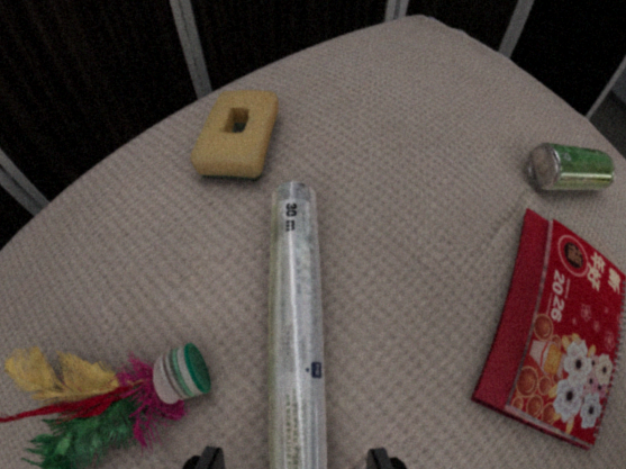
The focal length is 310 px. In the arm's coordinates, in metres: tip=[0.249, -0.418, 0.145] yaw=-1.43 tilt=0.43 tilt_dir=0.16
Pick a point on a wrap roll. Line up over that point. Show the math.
Wrap roll: at (293, 442)
Where the gripper would land: (298, 446)
Offset right in the picture ~ -0.003 m
Offset up in the picture ~ 0.002 m
Picture right, in the arm's axes = (cos(yaw), sin(yaw)) = (cos(-1.43), sin(-1.43)) = (0.140, -0.990)
Picture up, in the arm's axes = (-sin(yaw), cos(yaw)) = (0.990, 0.140)
Move = offset right * picture right + offset up * picture up = -0.003 * (0.140, -0.990) + 0.002 * (0.990, 0.140) = (0.002, 0.003) m
Goal = tip + move = (0.249, -0.418) + (0.002, 0.003) = (0.251, -0.415) m
Distance to move = sqrt(0.002**2 + 0.003**2) = 0.004 m
Lined up before moving (within 0.02 m)? 0.004 < 0.02, so yes
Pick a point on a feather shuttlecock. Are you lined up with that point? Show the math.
Feather shuttlecock: at (184, 377)
Where the gripper would land: (298, 446)
Offset right in the picture ~ -0.076 m
Offset up in the picture ~ 0.041 m
Picture right, in the arm's axes = (cos(yaw), sin(yaw)) = (cos(-1.43), sin(-1.43)) = (0.140, -0.990)
Picture up, in the arm's axes = (-sin(yaw), cos(yaw)) = (0.990, 0.140)
Move = offset right * picture right + offset up * picture up = -0.076 * (0.140, -0.990) + 0.041 * (0.990, 0.140) = (0.030, 0.081) m
Goal = tip + move = (0.249, -0.418) + (0.030, 0.081) = (0.279, -0.337) m
Distance to move = sqrt(0.030**2 + 0.081**2) = 0.086 m
Lined up (within 0.02 m)? 0.086 >= 0.02, so no
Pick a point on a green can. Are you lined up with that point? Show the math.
Green can: at (545, 163)
Where the gripper would land: (298, 446)
Offset right in the picture ~ 0.283 m
Offset up in the picture ~ 0.247 m
Picture right, in the arm's axes = (cos(yaw), sin(yaw)) = (cos(-1.43), sin(-1.43)) = (0.140, -0.990)
Picture up, in the arm's axes = (-sin(yaw), cos(yaw)) = (0.990, 0.140)
Move = offset right * picture right + offset up * picture up = 0.283 * (0.140, -0.990) + 0.247 * (0.990, 0.140) = (0.284, -0.246) m
Goal = tip + move = (0.249, -0.418) + (0.284, -0.246) = (0.533, -0.664) m
Distance to move = sqrt(0.284**2 + (-0.246)**2) = 0.376 m
Lined up (within 0.02 m)? 0.376 >= 0.02, so no
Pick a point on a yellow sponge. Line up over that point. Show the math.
Yellow sponge: at (227, 145)
Where the gripper would land: (298, 446)
Offset right in the picture ~ -0.068 m
Offset up in the picture ~ 0.245 m
Picture right, in the arm's axes = (cos(yaw), sin(yaw)) = (cos(-1.43), sin(-1.43)) = (0.140, -0.990)
Picture up, in the arm's axes = (-sin(yaw), cos(yaw)) = (0.990, 0.140)
Move = offset right * picture right + offset up * picture up = -0.068 * (0.140, -0.990) + 0.245 * (0.990, 0.140) = (0.233, 0.102) m
Goal = tip + move = (0.249, -0.418) + (0.233, 0.102) = (0.482, -0.316) m
Distance to move = sqrt(0.233**2 + 0.102**2) = 0.254 m
Lined up before moving (within 0.02 m)? 0.254 >= 0.02, so no
